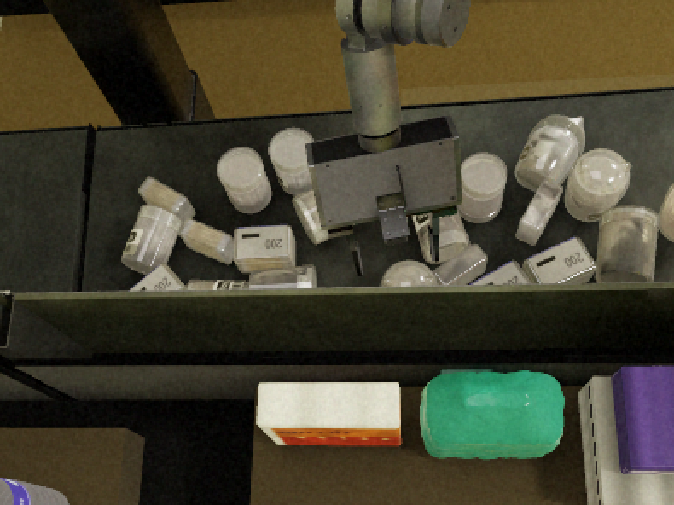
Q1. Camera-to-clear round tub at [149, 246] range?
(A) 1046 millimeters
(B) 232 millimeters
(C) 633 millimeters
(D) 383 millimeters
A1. A

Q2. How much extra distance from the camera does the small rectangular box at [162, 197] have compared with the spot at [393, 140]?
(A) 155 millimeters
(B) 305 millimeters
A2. B

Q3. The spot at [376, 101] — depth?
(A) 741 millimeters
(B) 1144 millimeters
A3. A

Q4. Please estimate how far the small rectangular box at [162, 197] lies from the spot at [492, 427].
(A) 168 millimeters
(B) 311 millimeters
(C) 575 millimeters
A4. C

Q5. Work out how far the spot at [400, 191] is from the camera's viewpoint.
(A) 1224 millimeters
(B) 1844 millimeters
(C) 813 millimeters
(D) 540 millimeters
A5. C

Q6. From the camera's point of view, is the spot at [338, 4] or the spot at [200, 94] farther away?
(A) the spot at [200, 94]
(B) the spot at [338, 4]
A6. A

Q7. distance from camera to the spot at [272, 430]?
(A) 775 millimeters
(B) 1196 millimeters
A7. A

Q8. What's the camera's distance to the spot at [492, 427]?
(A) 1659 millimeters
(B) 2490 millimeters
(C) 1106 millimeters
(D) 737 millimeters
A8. D

